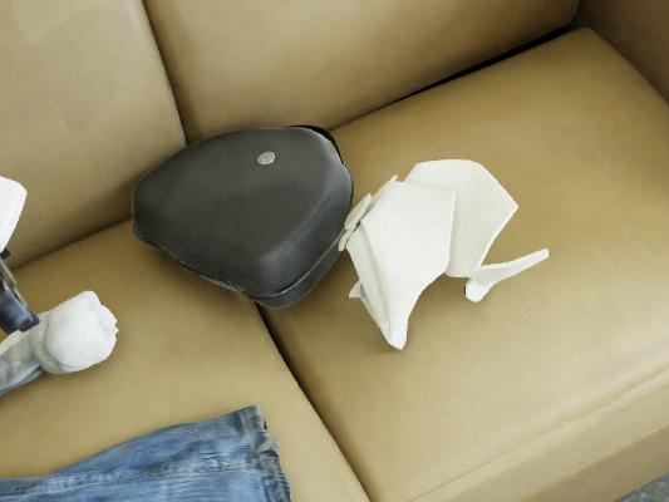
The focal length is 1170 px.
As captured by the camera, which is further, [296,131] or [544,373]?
[296,131]

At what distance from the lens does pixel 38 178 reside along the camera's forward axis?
1.355 metres

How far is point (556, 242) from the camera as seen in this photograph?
1.366m

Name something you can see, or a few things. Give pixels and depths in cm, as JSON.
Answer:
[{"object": "dark grey rounded case", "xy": [262, 237], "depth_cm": 129.0}]

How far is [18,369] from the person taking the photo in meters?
1.292

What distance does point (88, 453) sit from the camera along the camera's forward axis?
125.7 cm

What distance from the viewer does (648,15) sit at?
1483 millimetres

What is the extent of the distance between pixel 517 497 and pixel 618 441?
140 mm

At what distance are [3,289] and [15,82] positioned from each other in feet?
0.933

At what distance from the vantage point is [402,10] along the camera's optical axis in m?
1.411

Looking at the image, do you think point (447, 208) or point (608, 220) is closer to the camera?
point (447, 208)

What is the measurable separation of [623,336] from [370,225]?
32.1 cm

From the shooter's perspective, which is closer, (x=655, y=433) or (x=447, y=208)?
(x=447, y=208)

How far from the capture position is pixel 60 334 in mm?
1264

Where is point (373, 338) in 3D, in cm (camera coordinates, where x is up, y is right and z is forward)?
(-9.9, 4.4, 133.1)

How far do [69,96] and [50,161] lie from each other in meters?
0.087

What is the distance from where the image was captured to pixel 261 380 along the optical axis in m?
1.322

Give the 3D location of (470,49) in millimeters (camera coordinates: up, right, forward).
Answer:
(269, 181, 1560)
